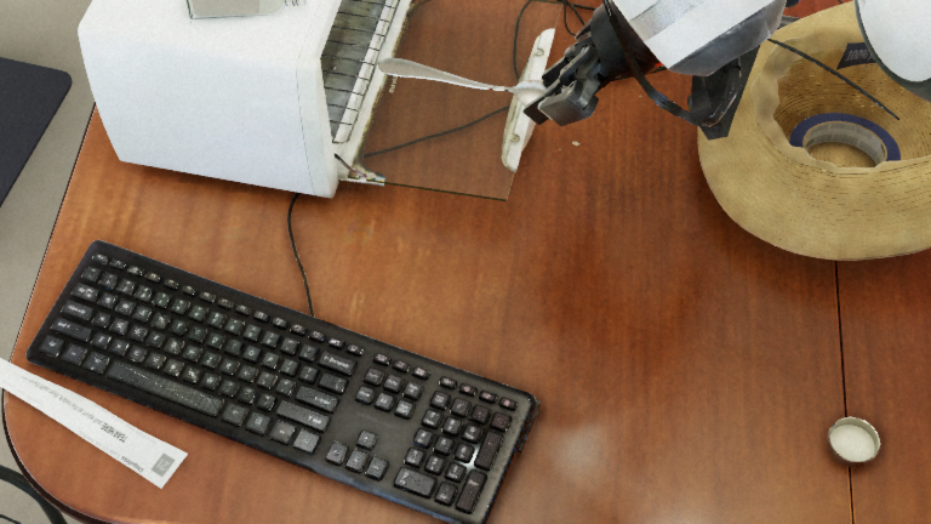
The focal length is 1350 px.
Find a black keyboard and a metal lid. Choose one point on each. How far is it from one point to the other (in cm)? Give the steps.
Black keyboard: at (270, 372), depth: about 121.1 cm
Metal lid: at (858, 448), depth: about 117.7 cm
Offset in the image plane: about 52.3 cm
Depth offset = 121.1 - 117.7 = 3.4 cm
Total distance = sqrt(offset in the image plane^2 + depth offset^2) = sqrt(52.3^2 + 3.4^2) = 52.4 cm
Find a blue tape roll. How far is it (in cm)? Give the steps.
Position in the image: (835, 126)
Opposite edges: (796, 124), (898, 146)
Size in the image = sqrt((898 - 796)^2 + (146 - 124)^2) = 104 px
Actual size: about 10.0 cm
Depth = focal length * actual size / size in the image = 1350 * 10.0 / 104 = 129.8 cm
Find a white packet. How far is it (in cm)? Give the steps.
Position in the image: (126, 450)
Opposite edges: (78, 435), (95, 403)
Size in the image = sqrt((95 - 78)^2 + (435 - 403)^2) = 36 px
Actual size: about 3.3 cm
Depth = focal length * actual size / size in the image = 1350 * 3.3 / 36 = 123.8 cm
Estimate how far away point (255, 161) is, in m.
1.285
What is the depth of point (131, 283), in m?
1.259
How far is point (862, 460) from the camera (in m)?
1.170
